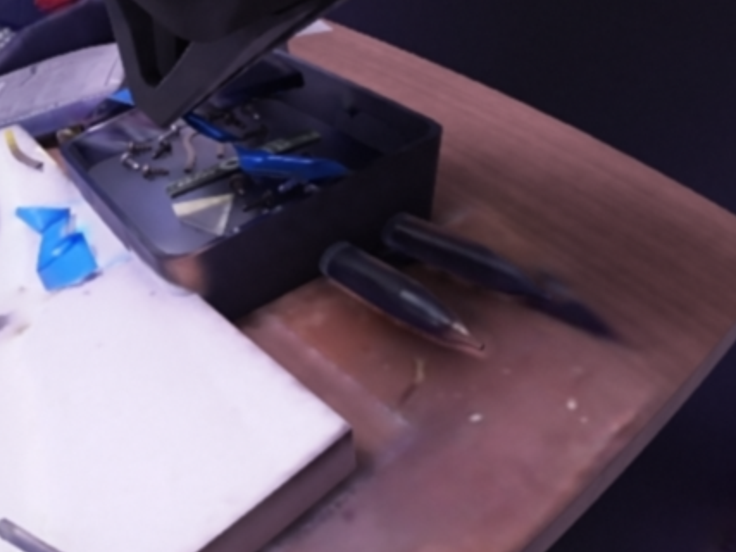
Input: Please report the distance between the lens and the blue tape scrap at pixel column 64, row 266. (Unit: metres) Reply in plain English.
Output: In camera coordinates, the blue tape scrap at pixel column 64, row 266 has a depth of 0.177 m.
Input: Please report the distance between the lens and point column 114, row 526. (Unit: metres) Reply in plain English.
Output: In camera coordinates, point column 114, row 526 has a depth of 0.119 m.
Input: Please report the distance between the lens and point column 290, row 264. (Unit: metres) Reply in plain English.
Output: In camera coordinates, point column 290, row 264 has a depth of 0.188 m.
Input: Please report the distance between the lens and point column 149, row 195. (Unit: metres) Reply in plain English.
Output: In camera coordinates, point column 149, row 195 has a depth of 0.206 m.
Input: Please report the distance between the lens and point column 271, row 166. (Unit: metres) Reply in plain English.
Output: In camera coordinates, point column 271, row 166 has a depth of 0.202 m.
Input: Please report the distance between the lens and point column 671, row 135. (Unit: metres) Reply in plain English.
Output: In camera coordinates, point column 671, row 135 has a depth of 0.305 m.
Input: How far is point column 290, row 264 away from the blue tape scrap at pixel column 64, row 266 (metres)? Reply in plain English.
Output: Straight-line distance, point column 290, row 264 to the blue tape scrap at pixel column 64, row 266: 0.066 m.
